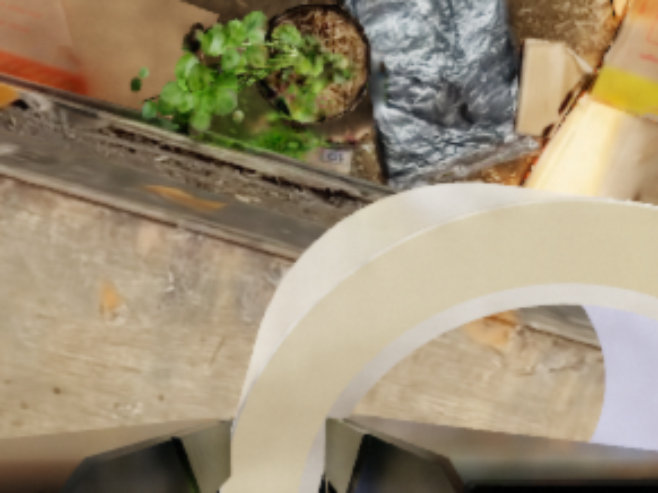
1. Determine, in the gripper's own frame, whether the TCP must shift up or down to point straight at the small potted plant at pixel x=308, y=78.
Up.
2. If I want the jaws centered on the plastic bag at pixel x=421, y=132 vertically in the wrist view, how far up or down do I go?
Up by 14.3 centimetres.
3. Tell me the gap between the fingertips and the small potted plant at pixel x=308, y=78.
31.9 centimetres.
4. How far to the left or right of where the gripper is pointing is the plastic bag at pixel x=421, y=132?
Right by 13.5 centimetres.
